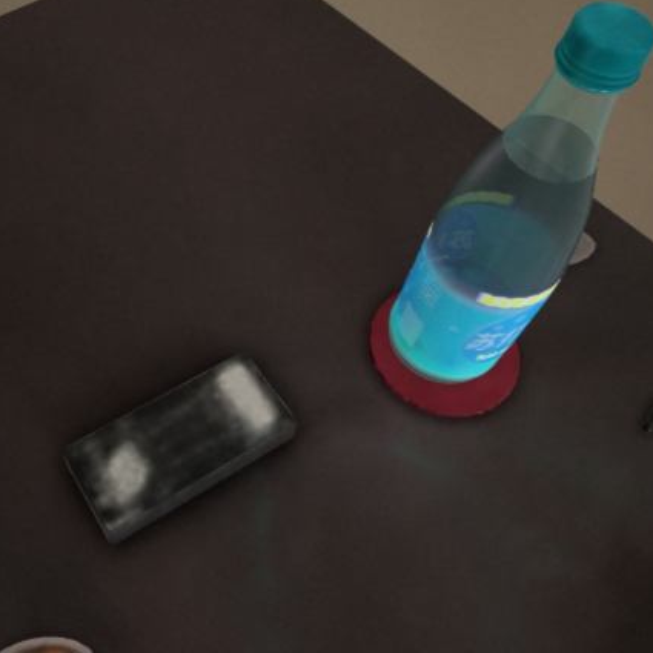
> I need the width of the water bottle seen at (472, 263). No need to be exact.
0.06 m
